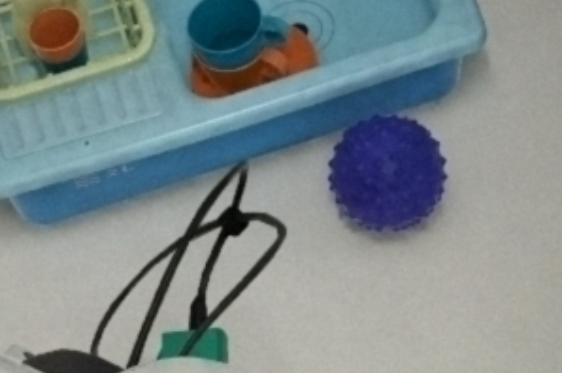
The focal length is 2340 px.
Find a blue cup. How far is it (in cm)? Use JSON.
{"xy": [238, 14], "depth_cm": 176.8}
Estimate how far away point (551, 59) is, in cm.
179.9
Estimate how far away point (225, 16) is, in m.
1.771
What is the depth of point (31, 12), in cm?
178.2
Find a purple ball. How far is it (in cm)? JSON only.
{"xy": [393, 166], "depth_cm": 168.2}
